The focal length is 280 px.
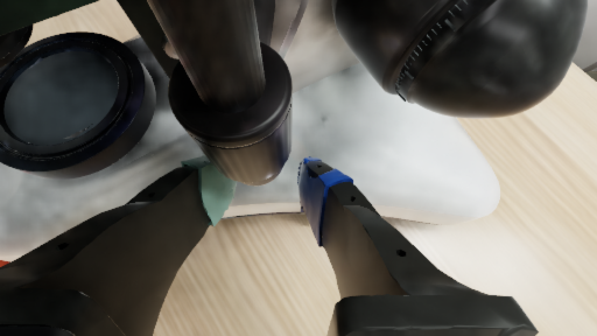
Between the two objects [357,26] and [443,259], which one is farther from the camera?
[443,259]

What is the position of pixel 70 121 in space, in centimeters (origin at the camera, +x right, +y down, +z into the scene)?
(-8.8, -1.8, 10.7)

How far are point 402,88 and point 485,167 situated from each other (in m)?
0.100

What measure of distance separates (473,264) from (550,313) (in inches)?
2.00

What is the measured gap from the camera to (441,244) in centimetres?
18.3

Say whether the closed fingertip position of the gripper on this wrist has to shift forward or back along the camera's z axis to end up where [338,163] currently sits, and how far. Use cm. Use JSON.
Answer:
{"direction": "forward", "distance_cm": 1.9}

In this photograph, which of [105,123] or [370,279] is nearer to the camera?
[370,279]

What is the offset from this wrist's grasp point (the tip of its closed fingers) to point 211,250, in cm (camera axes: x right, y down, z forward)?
(-4.2, 5.8, 5.4)

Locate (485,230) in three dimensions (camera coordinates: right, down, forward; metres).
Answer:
(0.126, 0.042, 0.186)

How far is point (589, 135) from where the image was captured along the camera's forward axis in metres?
0.211

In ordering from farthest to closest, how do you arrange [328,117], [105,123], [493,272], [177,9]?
[493,272] → [328,117] → [105,123] → [177,9]

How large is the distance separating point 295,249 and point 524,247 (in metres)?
0.151

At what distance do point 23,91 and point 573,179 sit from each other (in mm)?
321

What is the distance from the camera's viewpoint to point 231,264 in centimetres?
17.6

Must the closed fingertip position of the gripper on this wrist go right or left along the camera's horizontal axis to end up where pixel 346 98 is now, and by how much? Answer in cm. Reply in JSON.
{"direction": "right", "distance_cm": 3.9}

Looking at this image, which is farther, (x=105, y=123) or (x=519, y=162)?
(x=519, y=162)

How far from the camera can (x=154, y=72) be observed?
0.134m

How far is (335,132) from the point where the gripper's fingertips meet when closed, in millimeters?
40

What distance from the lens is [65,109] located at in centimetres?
10.7

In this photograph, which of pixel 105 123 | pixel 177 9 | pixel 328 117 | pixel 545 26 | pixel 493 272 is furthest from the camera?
pixel 493 272

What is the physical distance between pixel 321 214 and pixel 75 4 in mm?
89

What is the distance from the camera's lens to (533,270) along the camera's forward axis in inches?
7.03

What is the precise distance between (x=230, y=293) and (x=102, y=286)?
0.121m

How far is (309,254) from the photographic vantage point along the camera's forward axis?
0.586 ft

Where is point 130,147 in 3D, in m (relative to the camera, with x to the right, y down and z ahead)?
(-0.070, -0.008, 0.115)

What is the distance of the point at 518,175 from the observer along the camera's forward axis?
0.653 feet

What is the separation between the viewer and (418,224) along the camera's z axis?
0.186 m
